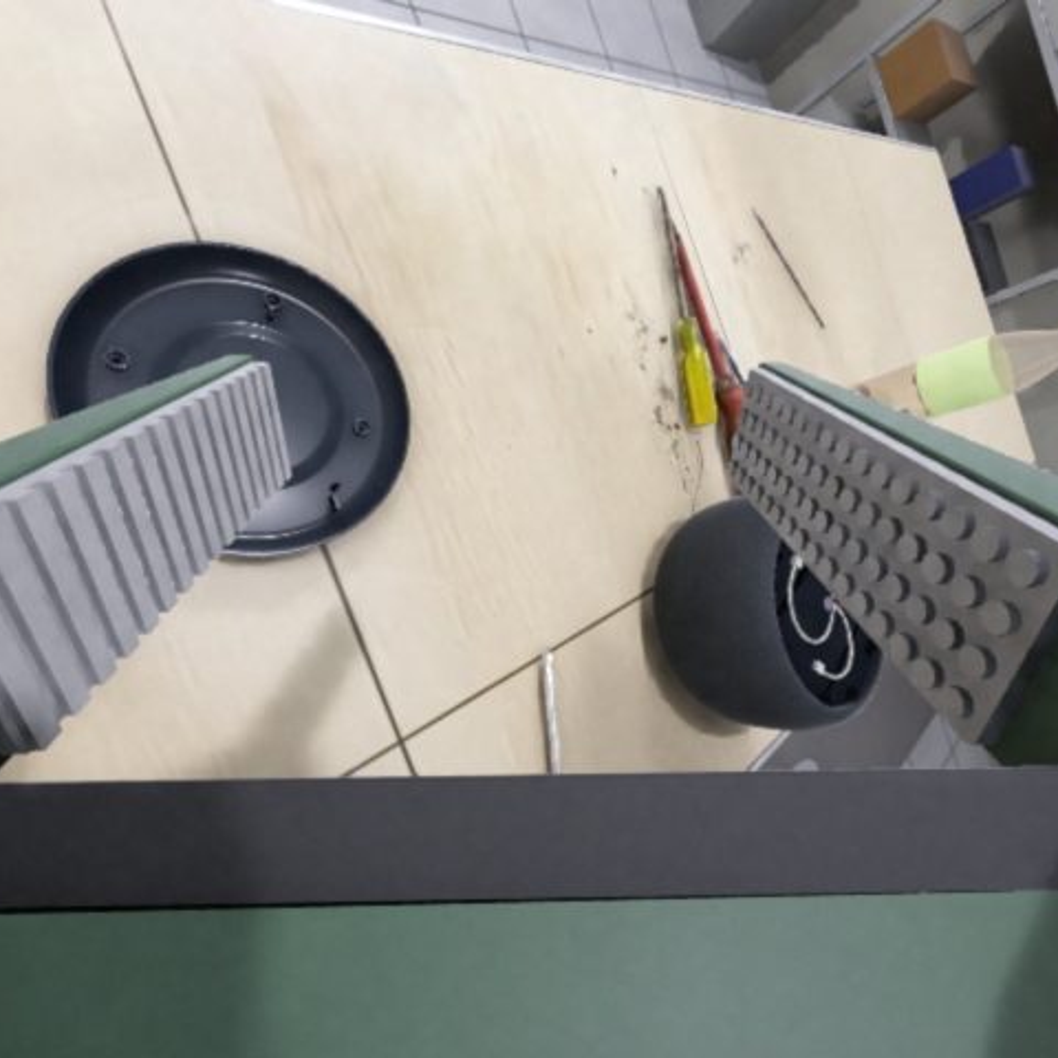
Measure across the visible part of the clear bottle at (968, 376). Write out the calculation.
Physical size ≈ 6.1 cm
Endpoints: (958, 346), (978, 405)
Size in the image = √((978 - 958)² + (405 - 346)²) = 62 px
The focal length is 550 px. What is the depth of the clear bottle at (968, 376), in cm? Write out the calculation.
Depth = focal length · physical size / size in the image = 550 · 6.1 / 62 = 54.1 cm
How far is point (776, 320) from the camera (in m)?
0.565
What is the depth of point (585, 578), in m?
0.370
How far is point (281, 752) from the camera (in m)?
0.254
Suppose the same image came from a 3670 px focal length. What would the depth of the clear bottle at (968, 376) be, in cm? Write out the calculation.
Depth = focal length · physical size / size in the image = 3670 · 6.1 / 62 = 361.1 cm
